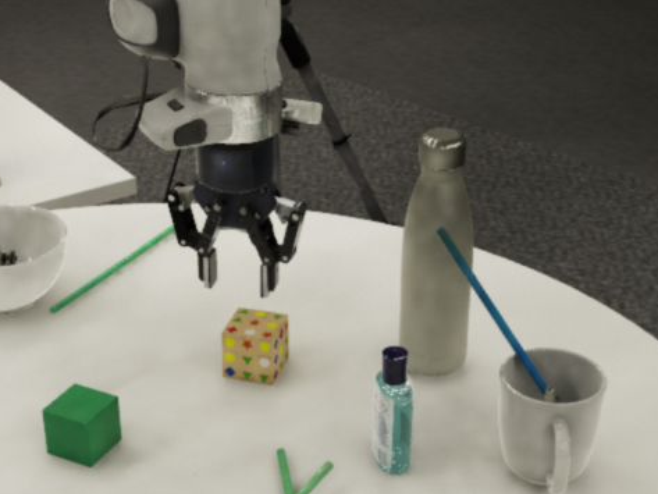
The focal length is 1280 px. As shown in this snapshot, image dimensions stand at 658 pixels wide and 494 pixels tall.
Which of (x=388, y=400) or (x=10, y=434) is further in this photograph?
(x=10, y=434)

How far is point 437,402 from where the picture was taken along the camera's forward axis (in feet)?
4.103

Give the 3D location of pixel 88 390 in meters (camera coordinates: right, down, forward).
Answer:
(-0.222, 0.132, 1.180)

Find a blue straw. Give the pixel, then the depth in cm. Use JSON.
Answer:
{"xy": [525, 362], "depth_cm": 114.0}

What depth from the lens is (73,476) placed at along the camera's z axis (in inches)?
45.07

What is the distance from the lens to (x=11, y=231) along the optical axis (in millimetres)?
1466

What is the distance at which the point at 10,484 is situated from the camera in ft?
3.720

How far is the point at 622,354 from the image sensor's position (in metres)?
1.332

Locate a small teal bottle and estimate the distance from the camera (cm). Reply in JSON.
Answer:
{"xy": [386, 440], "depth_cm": 113.3}

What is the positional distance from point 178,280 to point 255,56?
41.7 cm

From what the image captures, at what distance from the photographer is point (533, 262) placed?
121.67 inches

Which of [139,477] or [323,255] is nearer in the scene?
[139,477]

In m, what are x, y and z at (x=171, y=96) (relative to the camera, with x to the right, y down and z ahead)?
(-0.144, -0.137, 1.169)

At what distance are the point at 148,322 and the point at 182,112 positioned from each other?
12.82 inches

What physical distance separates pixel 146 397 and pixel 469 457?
0.323 metres

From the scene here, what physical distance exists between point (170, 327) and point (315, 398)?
0.207 metres

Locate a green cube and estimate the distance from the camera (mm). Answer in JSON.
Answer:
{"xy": [73, 415], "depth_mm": 1144}

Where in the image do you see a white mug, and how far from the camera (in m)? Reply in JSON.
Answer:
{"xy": [544, 433], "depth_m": 1.092}

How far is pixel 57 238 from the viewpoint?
1434 millimetres

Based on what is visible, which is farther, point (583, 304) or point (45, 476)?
point (583, 304)

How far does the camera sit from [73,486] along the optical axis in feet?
3.715
